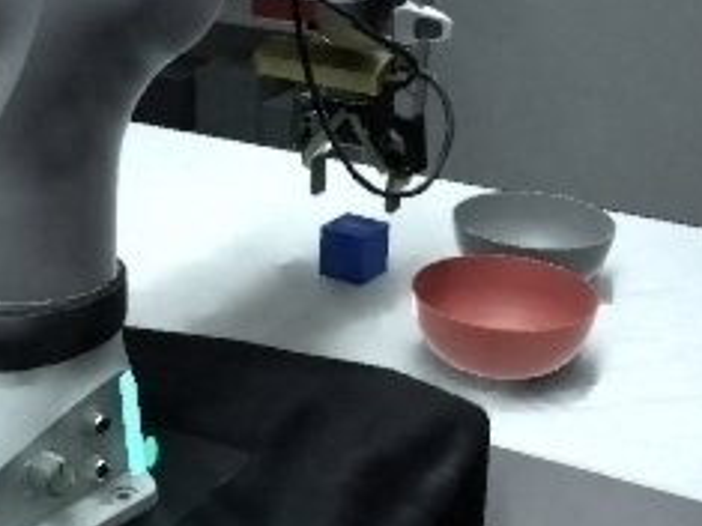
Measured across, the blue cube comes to 7 cm.
